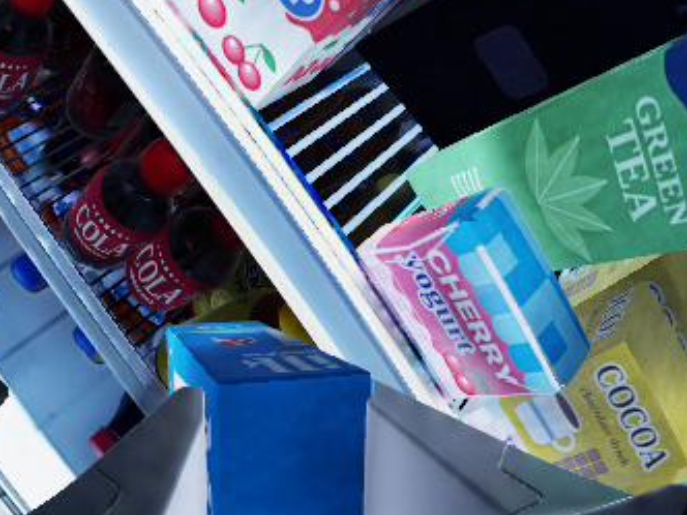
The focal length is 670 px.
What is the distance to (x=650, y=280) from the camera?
0.604ft

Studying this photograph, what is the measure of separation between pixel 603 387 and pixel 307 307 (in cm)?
9.1

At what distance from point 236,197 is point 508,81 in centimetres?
10.0

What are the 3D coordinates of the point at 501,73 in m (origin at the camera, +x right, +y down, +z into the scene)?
(0.055, -0.061, 0.218)

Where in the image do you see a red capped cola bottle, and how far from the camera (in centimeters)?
(13, 61), 33.8 centimeters

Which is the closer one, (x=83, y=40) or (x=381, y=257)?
(x=381, y=257)

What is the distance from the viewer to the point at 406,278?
0.19 m

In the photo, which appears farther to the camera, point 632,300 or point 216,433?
point 632,300

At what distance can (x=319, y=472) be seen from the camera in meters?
0.10

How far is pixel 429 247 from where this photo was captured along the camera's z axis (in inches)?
6.92

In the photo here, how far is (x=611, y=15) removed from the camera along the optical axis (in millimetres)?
186

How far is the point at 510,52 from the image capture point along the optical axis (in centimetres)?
21.2

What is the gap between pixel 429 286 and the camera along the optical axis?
0.18m

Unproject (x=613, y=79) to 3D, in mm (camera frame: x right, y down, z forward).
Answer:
(75, -47, 171)

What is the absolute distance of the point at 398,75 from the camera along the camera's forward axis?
0.24 metres

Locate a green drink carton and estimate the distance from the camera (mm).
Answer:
(681, 123), 157 mm

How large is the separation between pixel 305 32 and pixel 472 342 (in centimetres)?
9.4

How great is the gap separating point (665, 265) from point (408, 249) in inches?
2.98

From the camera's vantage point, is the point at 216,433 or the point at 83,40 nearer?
the point at 216,433
